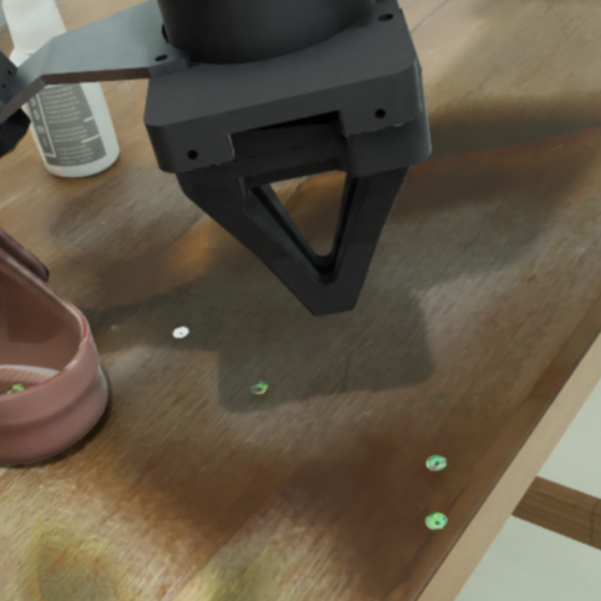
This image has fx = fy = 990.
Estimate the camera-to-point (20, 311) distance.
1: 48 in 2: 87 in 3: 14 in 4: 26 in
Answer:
3
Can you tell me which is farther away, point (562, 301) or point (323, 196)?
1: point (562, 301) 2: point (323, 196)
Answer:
2
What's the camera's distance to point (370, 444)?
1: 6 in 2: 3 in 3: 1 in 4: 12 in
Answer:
4
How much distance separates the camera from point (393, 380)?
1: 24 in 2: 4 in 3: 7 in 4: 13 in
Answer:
4
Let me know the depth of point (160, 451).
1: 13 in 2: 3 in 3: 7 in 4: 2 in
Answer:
1
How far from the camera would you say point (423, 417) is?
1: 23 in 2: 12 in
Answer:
2
